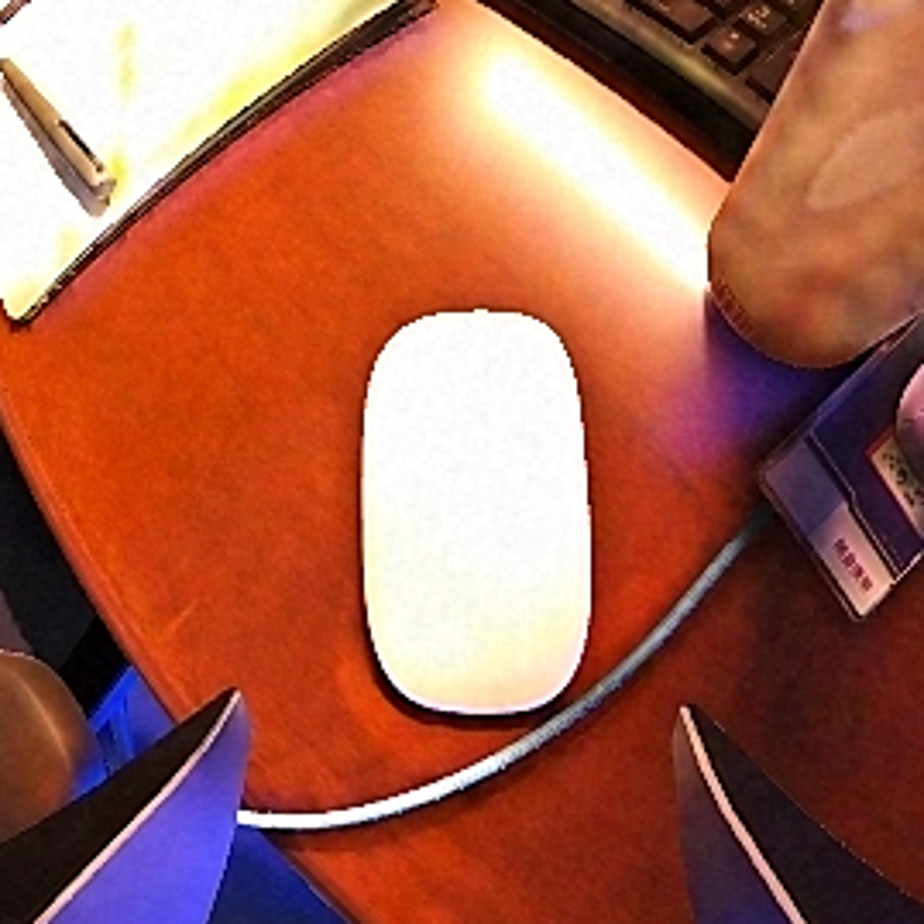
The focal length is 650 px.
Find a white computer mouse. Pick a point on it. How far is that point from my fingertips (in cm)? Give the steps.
Where the fingertips would meet: pixel (460, 732), depth ≈ 9.8 cm
White computer mouse: pixel (451, 640), depth ≈ 15.8 cm
Ahead = object depth - fingertip depth = 15.8 - 9.8 = 6.0 cm
Right of the fingertips ≈ -0.6 cm
Down from the fingertips ≈ 0.5 cm
Distance = √(ahead² + right² + down²) = √(6.0² + (-0.6)² + 0.5²) = 6.1 cm
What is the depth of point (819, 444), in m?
0.173
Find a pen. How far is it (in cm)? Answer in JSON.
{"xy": [80, 156], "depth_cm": 19.6}
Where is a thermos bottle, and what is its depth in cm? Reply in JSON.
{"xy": [905, 108], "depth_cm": 8.2}
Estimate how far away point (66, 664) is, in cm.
45.3
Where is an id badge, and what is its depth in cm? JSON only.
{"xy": [863, 558], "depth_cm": 16.8}
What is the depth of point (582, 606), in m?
0.160
